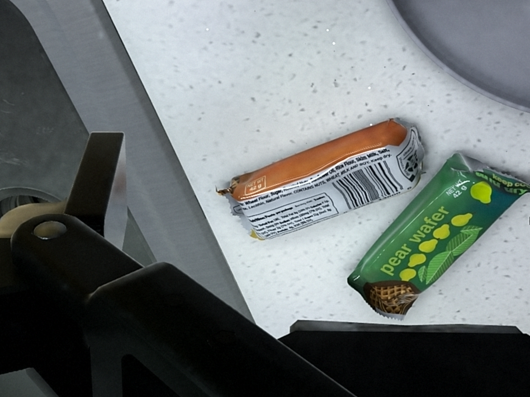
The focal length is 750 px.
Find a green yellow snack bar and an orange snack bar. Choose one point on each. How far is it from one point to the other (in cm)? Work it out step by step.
Green yellow snack bar: at (432, 247), depth ≈ 45.0 cm
Orange snack bar: at (331, 182), depth ≈ 42.7 cm
Gap across the image ≈ 7.7 cm
Depth gap = 45.0 − 42.7 = 2.3 cm
Straight-line distance = √(gap across the image² + depth gap²) = √(7.7² + 2.3²) = 8.0 cm
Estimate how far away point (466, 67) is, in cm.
39.1
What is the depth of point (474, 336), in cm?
9.6
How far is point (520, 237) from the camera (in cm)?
46.1
